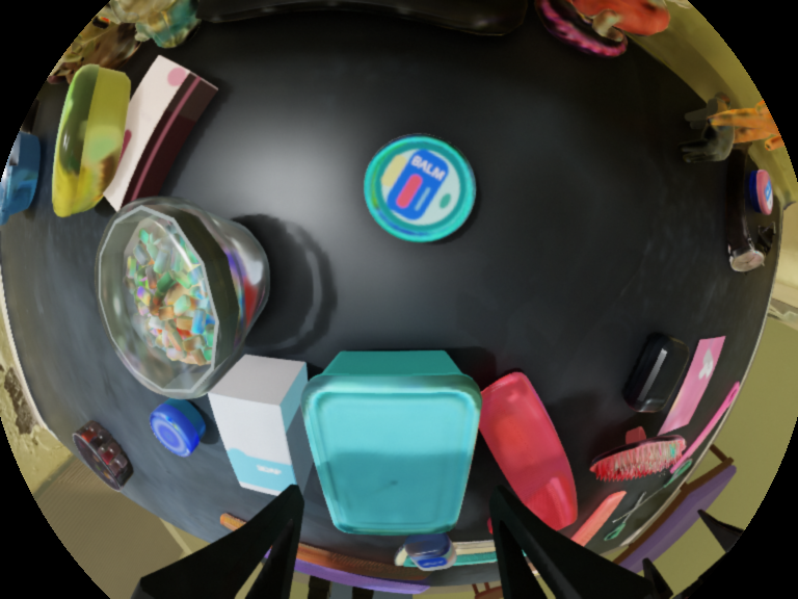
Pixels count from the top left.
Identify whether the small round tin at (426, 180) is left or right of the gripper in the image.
Right.
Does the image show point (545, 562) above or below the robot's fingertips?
Below.
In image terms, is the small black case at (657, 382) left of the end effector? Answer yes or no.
No.
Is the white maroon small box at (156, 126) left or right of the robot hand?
Left.
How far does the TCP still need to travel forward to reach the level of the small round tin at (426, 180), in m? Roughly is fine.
~0.04 metres.
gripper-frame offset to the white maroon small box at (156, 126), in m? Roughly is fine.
0.11 metres to the left, 0.16 metres up, 0.03 metres forward.
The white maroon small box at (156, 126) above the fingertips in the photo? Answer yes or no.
Yes.
